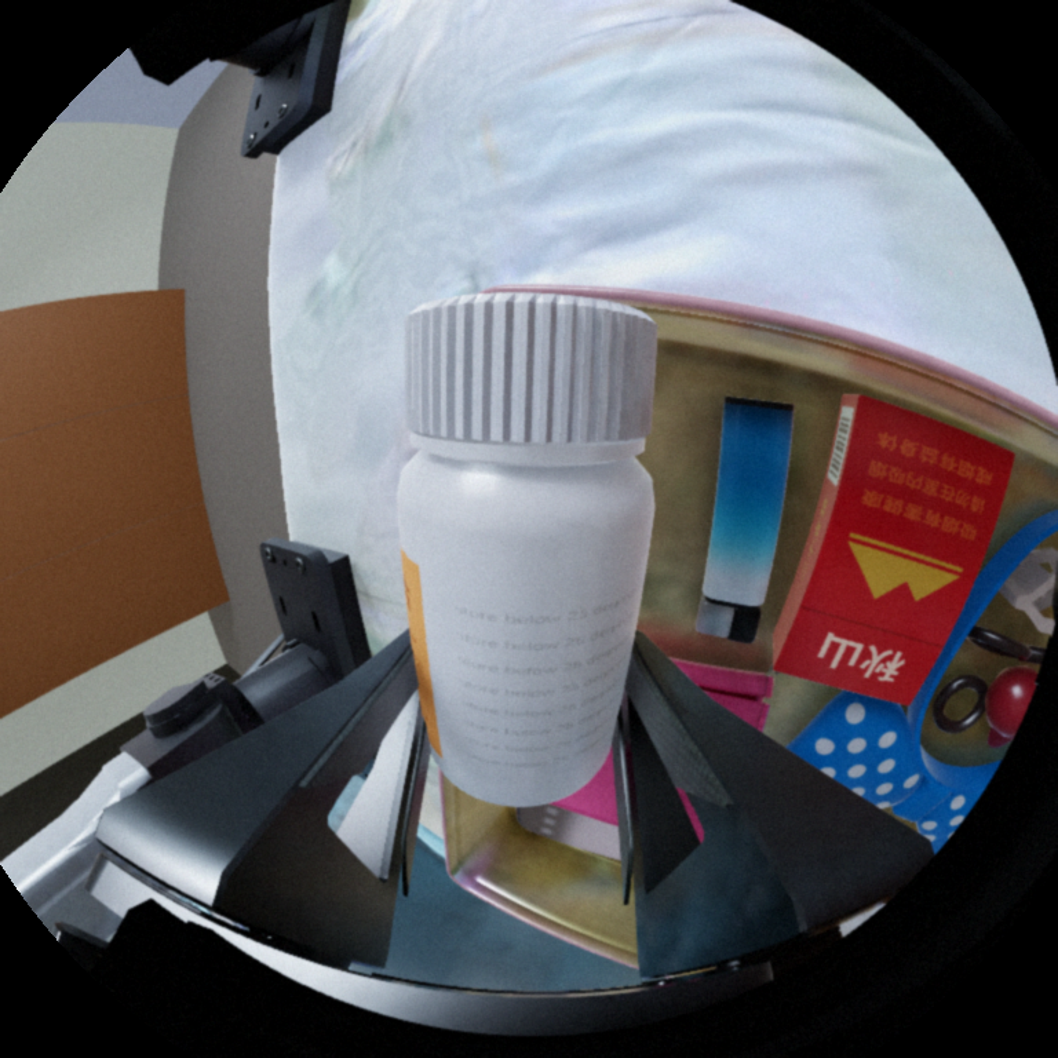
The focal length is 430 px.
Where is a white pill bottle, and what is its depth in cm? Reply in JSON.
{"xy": [539, 650], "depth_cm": 6.5}
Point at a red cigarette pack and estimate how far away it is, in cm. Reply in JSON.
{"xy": [937, 525], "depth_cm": 8.0}
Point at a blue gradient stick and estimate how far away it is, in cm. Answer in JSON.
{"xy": [729, 590], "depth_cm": 12.7}
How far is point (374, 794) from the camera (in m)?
0.075
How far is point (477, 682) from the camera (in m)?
0.069
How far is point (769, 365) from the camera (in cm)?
11.2
